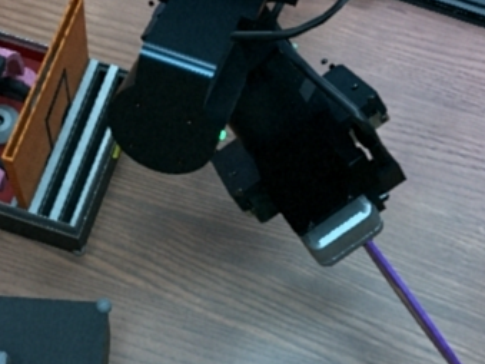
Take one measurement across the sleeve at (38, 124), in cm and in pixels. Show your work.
Actual size: about 15.0 cm
Opposite edges: (12, 189), (84, 15)
Size in the image = sqrt((84 - 12)^2 + (189 - 15)^2) = 188 px
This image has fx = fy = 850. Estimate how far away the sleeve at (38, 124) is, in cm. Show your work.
Depth = focal length * actual size / size in the image = 850 * 15.0 / 188 = 67.8 cm
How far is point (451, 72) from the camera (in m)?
0.807
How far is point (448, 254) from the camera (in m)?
0.746
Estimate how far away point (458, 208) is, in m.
0.760
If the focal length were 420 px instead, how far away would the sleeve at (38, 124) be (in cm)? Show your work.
Depth = focal length * actual size / size in the image = 420 * 15.0 / 188 = 33.5 cm
